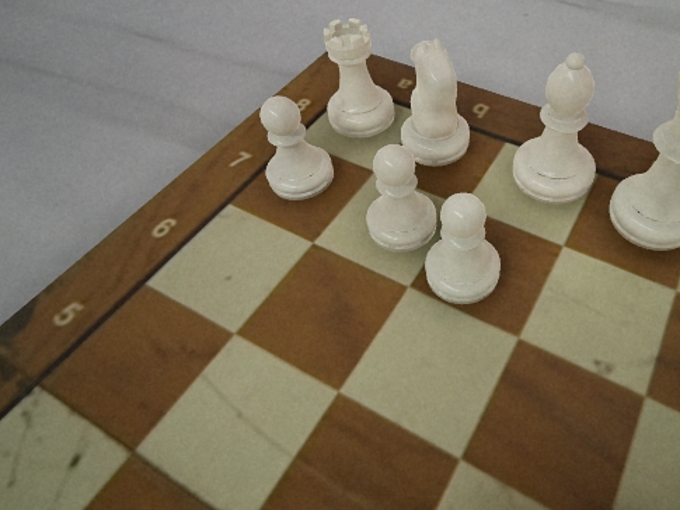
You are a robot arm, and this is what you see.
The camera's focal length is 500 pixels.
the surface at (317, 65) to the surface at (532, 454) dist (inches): 5.0
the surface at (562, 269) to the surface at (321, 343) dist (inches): 2.1
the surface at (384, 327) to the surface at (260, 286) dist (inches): 1.1
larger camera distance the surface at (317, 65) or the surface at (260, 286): surface at (317, 65)
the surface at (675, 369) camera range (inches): 3.3
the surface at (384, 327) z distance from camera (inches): 4.1
